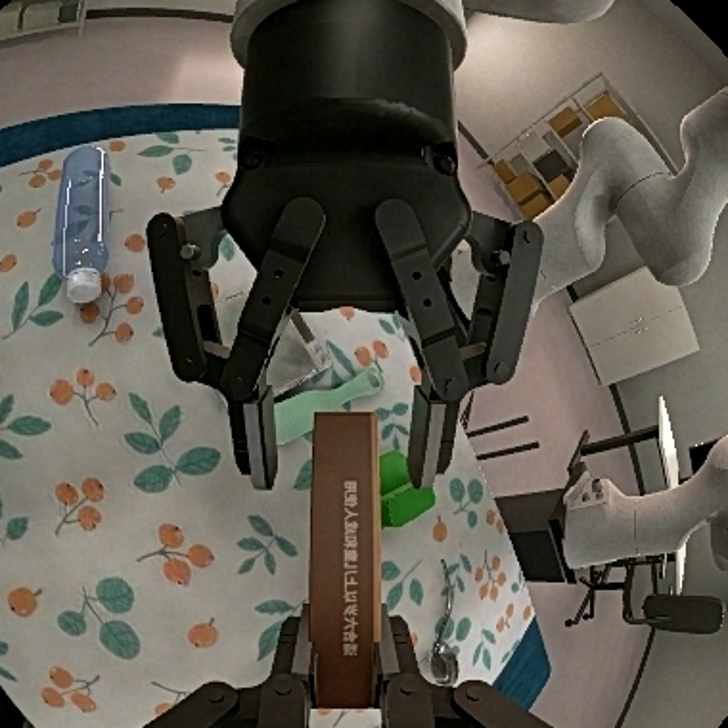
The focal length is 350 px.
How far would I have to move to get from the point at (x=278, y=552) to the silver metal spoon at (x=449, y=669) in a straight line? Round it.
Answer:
The straight-line distance between the point at (x=278, y=552) and the silver metal spoon at (x=449, y=669) is 10 in.
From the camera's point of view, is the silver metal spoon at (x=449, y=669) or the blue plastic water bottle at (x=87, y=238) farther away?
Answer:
Comparing how far the blue plastic water bottle at (x=87, y=238) and the silver metal spoon at (x=449, y=669) are from the camera, the farther is the silver metal spoon.
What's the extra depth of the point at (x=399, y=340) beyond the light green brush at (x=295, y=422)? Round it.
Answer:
The depth gap between the light green brush at (x=295, y=422) and the farther point at (x=399, y=340) is 6 in.
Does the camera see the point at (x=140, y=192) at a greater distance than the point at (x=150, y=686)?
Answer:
Yes
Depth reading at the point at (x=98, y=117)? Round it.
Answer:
The range from the camera to the point at (x=98, y=117) is 12 in.
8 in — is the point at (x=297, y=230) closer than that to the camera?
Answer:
Yes
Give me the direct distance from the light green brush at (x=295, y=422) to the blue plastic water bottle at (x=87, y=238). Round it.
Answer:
Measured point to point, the light green brush at (x=295, y=422) and the blue plastic water bottle at (x=87, y=238) are 10 in apart.
